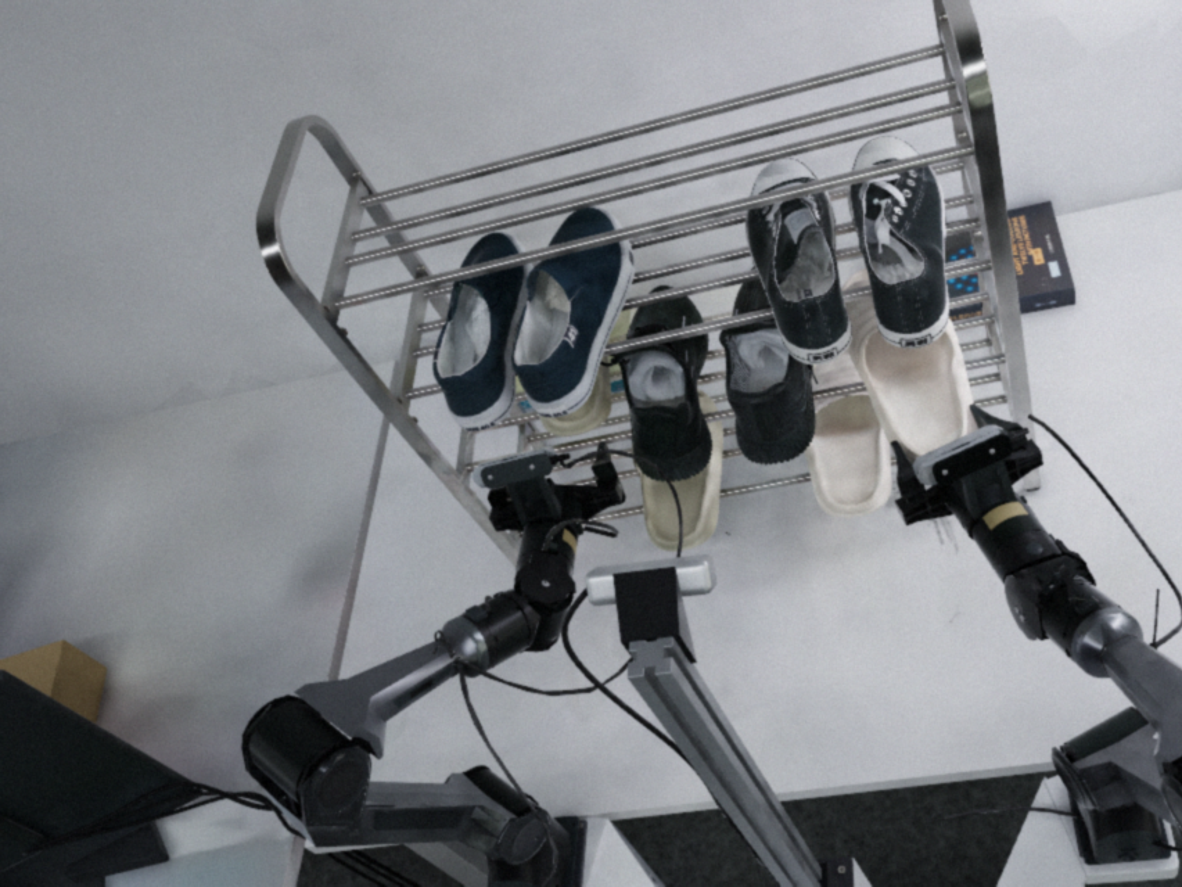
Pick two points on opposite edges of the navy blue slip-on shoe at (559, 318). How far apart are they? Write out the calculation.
True size: about 9.3 cm
Endpoints: (525, 305), (609, 337)
Size in pixels = sqrt((609 - 525)^2 + (337 - 305)^2) = 90 px
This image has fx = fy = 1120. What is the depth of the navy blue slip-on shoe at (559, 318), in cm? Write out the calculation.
Distance from the camera = focal length * true size / size in pixels = 1120 * 9.3 / 90 = 115.7 cm
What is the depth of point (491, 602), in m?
1.03
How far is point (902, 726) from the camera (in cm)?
121.8
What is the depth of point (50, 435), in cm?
197.4
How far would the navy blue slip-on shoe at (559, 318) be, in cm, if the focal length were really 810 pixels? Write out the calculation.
Distance from the camera = focal length * true size / size in pixels = 810 * 9.3 / 90 = 83.7 cm
